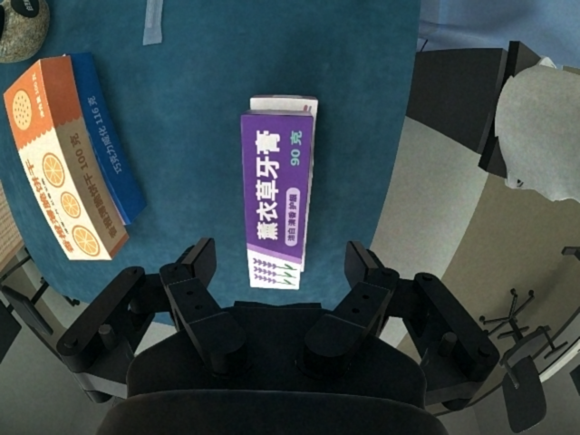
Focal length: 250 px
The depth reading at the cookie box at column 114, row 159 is 23.9 cm.
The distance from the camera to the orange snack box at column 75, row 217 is 20.3 cm.
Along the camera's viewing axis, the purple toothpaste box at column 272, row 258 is 25.2 cm out.
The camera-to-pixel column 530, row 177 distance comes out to 19.3 cm.
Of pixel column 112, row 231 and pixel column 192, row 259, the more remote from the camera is pixel column 112, row 231.
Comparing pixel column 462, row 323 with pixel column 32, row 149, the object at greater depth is pixel column 32, row 149.
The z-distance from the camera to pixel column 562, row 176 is 14.0 cm.
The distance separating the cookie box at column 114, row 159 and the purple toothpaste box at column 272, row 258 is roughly 21.4 cm.
